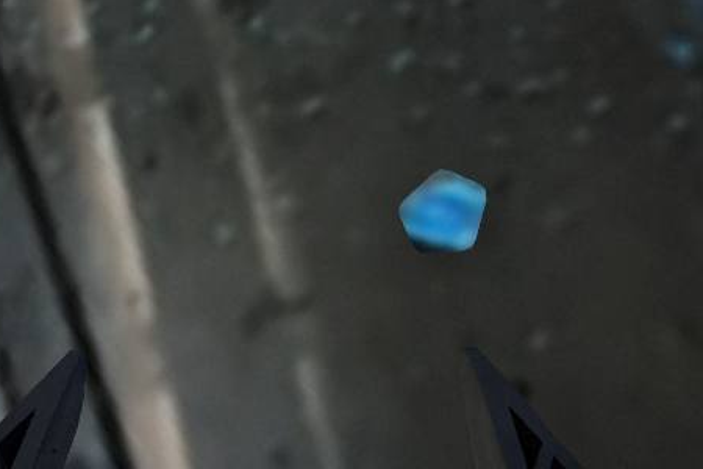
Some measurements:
Prompt: how much distance between gripper fingers and the small blue chip
[millimeters]
Response: I'd put it at 74mm.

Prompt: The spot at pixel [452, 224]: nearer than 40mm to the end effector's fingertips?
Response: No.

Prompt: Does the spot at pixel [413, 193] lie on the left-hand or right-hand side of the gripper?
Response: From what I can see, right.

Prompt: How far ahead of the fingertips, along the approach axis, is the spot at pixel [421, 216] (millimeters)?
Response: 59mm along the approach axis.

Prompt: What is the lateral distance, with direction, from the gripper tips to the spot at pixel [421, 216] (millimeters)?
Response: 27mm to the right, roughly.

